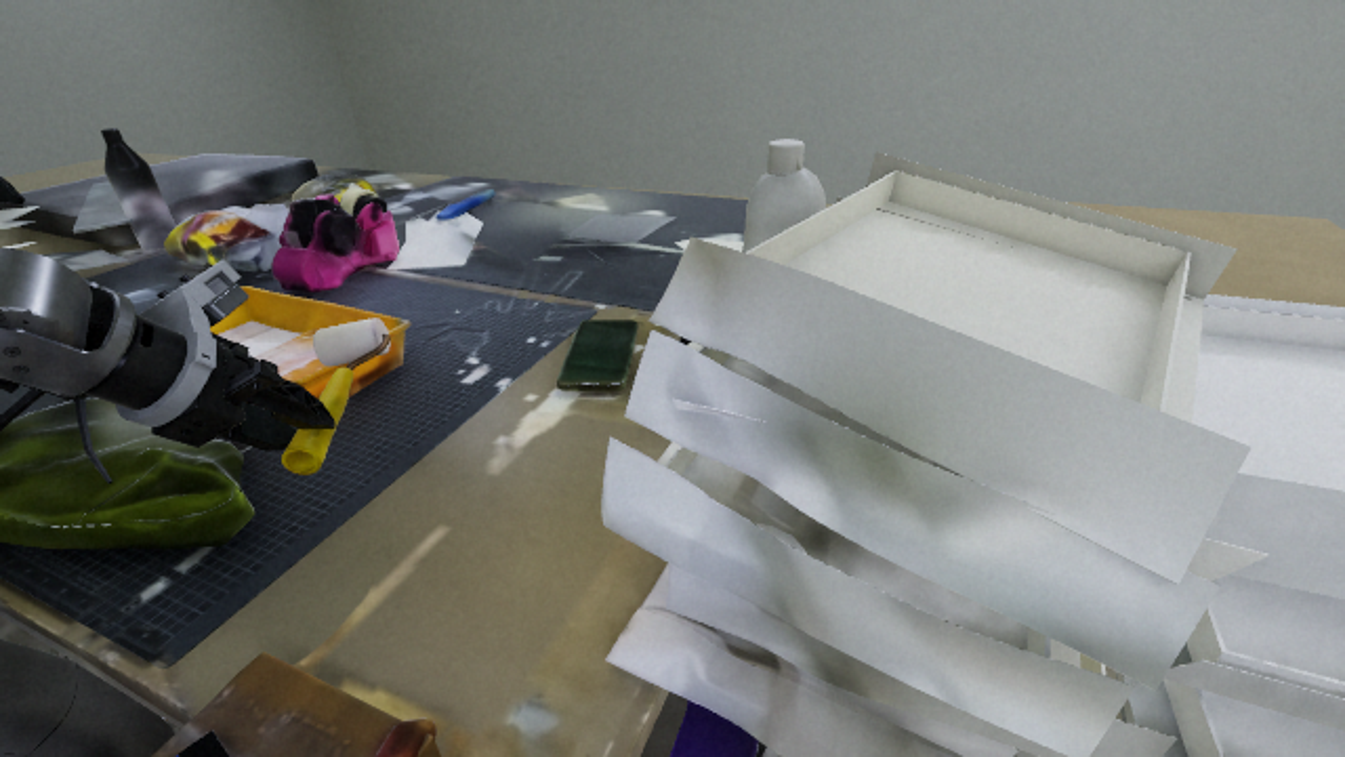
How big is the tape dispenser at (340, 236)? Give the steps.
Physical size ≈ 18.8 cm
Endpoints: (273, 257), (392, 221)
Apparent size = √((392 - 273)² + (257 - 221)²) = 124 px
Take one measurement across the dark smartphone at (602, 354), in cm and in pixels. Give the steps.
Physical size ≈ 8.0 cm
Endpoints: (565, 353), (632, 356)
Apparent size = √((632 - 565)² + (356 - 353)²) = 67 px
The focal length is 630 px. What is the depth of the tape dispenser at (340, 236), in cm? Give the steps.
Distance from the camera = focal length · physical size / apparent size = 630 · 18.8 / 124 = 95.5 cm
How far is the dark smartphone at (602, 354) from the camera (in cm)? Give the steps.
Distance from the camera = focal length · physical size / apparent size = 630 · 8.0 / 67 = 75.2 cm
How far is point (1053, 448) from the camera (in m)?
0.258
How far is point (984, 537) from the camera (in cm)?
26.4
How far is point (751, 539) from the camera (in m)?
0.310
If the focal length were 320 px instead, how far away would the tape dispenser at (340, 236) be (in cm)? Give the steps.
Distance from the camera = focal length · physical size / apparent size = 320 · 18.8 / 124 = 48.5 cm
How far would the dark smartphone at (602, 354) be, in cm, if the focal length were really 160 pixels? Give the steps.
Distance from the camera = focal length · physical size / apparent size = 160 · 8.0 / 67 = 19.1 cm
